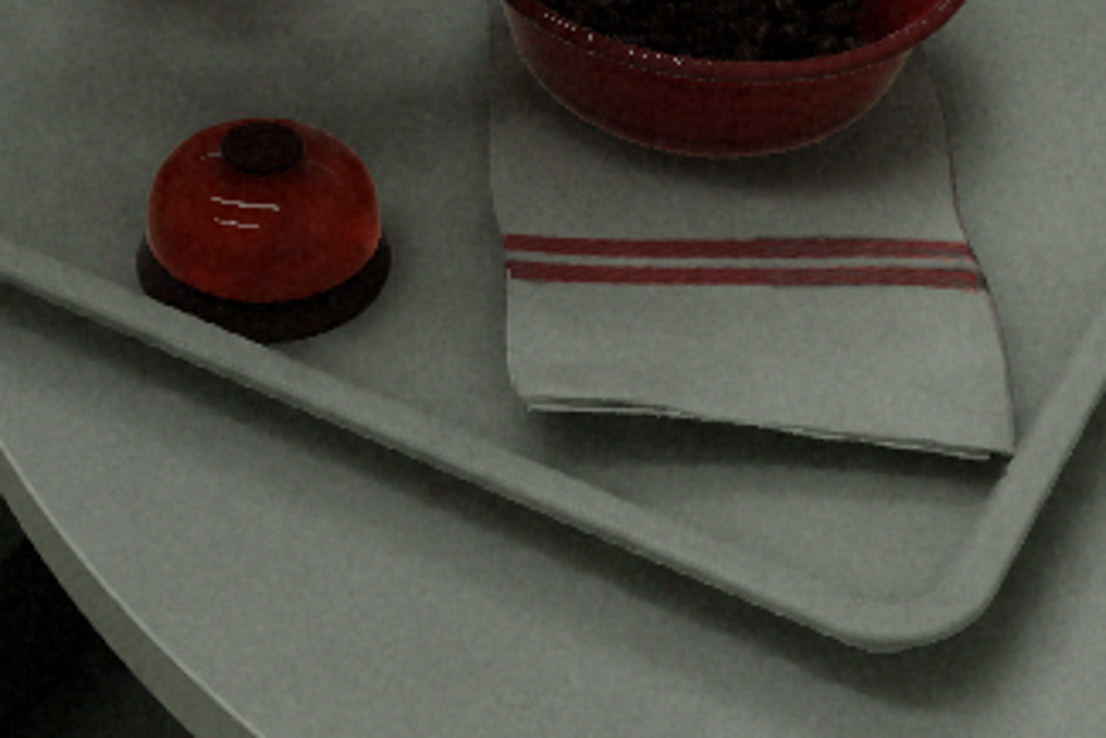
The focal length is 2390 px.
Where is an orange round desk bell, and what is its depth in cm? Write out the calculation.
Location: (290, 205)
Edge pixels: (143, 231), (383, 231)
Span in the image = 383 - 143 = 240 px
True span: about 6.5 cm
Depth = focal length * true span / span in the image = 2390 * 6.5 / 240 = 64.7 cm
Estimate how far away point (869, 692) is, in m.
0.61
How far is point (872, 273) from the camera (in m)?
0.71
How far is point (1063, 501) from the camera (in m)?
0.67
